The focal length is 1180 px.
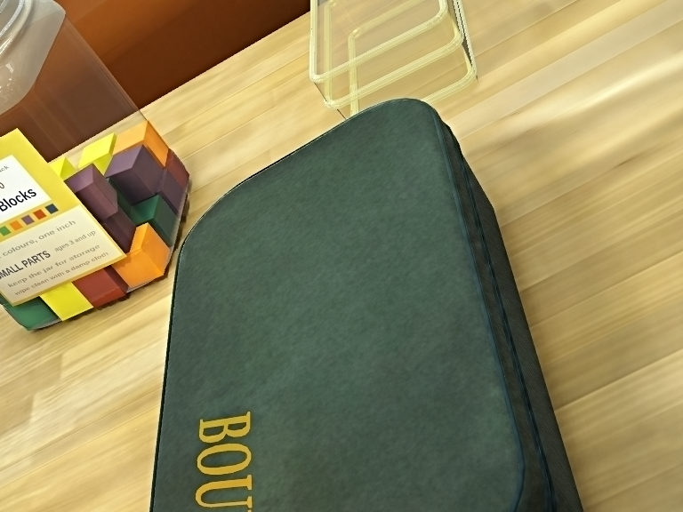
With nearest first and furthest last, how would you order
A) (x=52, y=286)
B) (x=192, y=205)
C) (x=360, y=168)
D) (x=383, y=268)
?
(x=383, y=268) → (x=360, y=168) → (x=52, y=286) → (x=192, y=205)

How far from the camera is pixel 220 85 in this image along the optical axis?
2.977ft

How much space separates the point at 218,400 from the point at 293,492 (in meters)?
0.077

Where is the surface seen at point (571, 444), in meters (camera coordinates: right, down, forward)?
(0.092, 0.076, 0.473)

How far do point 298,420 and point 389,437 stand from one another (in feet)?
0.153

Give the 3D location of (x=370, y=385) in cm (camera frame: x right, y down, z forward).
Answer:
(1.1, 4.9, 44.6)

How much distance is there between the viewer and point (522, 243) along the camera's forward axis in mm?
581

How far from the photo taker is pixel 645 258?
1.735ft

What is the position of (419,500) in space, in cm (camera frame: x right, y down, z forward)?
(2.6, 8.1, 39.0)

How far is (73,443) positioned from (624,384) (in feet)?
1.052

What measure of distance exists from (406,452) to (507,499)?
0.049 m

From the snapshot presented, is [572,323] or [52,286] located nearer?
[572,323]

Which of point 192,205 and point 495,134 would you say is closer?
point 495,134

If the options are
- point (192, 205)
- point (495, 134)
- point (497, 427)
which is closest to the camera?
point (497, 427)

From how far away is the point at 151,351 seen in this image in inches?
26.85

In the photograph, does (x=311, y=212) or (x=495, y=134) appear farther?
(x=495, y=134)

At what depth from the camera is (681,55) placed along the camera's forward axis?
2.058ft

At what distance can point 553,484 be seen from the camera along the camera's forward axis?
0.396 meters

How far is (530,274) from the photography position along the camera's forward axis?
0.561 m

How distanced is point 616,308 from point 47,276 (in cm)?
37.1

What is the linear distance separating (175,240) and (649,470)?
1.288 ft

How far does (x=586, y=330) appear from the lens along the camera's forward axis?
0.515 meters

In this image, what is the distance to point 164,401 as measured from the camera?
514 millimetres
